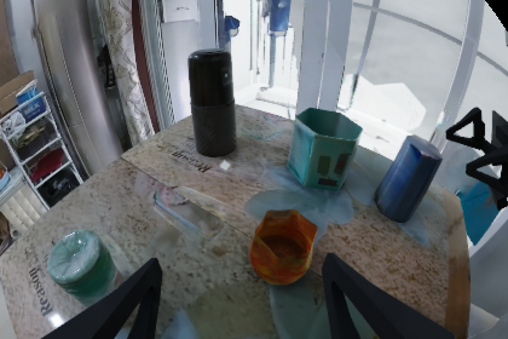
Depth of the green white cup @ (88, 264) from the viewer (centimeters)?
14.6 centimeters
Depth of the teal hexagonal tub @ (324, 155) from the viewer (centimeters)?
27.7 centimeters
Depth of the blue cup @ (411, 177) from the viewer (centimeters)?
22.4 centimeters
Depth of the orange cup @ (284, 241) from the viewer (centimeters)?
25.6 centimeters
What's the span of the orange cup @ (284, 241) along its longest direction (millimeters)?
80 millimeters
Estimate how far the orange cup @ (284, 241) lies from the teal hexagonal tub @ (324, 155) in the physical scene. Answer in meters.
0.128 meters
